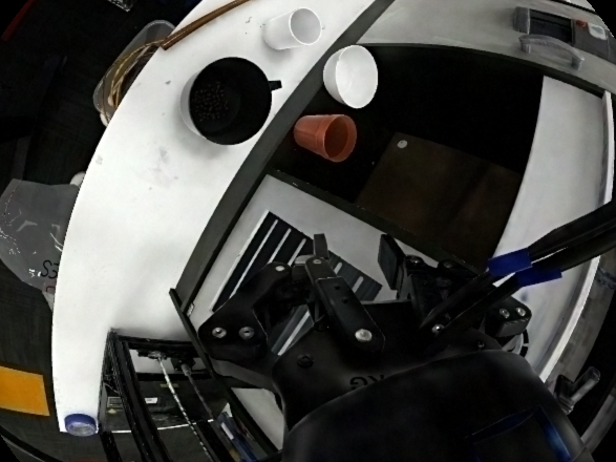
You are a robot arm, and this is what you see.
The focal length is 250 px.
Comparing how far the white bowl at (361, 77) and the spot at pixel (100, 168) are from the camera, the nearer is the spot at pixel (100, 168).
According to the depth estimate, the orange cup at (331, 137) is 41.6 centimeters from the camera.
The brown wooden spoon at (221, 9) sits 27.4 centimeters from the camera.
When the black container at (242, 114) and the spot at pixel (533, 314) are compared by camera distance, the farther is the black container at (242, 114).
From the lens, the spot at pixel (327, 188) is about 52.1 centimeters away.
